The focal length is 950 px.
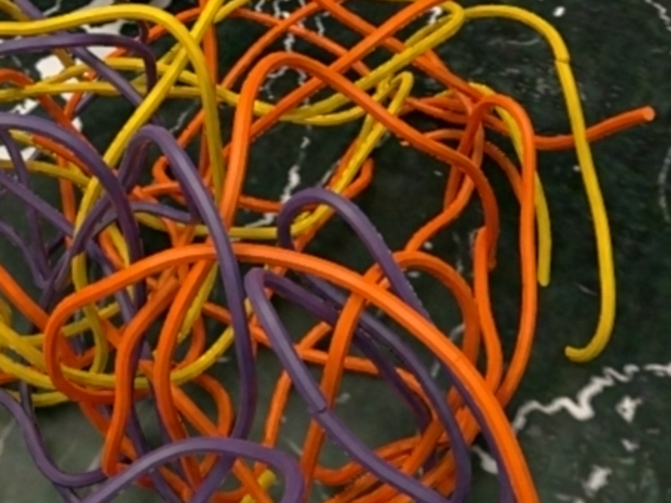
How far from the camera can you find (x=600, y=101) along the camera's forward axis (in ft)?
0.702

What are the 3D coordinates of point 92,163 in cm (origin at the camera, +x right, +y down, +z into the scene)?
(-2.9, -1.0, 11.1)

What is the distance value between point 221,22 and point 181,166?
126 millimetres

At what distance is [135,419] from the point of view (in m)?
0.144

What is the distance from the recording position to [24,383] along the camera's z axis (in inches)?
6.40

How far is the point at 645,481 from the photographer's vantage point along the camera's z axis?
6.30 inches

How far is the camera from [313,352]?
0.553ft

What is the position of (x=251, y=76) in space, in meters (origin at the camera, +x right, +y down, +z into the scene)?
(-0.011, -0.023, 0.124)

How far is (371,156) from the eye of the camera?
0.664 feet

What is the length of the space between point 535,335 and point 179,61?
0.081 m

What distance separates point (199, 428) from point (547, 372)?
6.4 cm

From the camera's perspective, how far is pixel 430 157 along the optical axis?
20.2cm

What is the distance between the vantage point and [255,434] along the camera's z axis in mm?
163
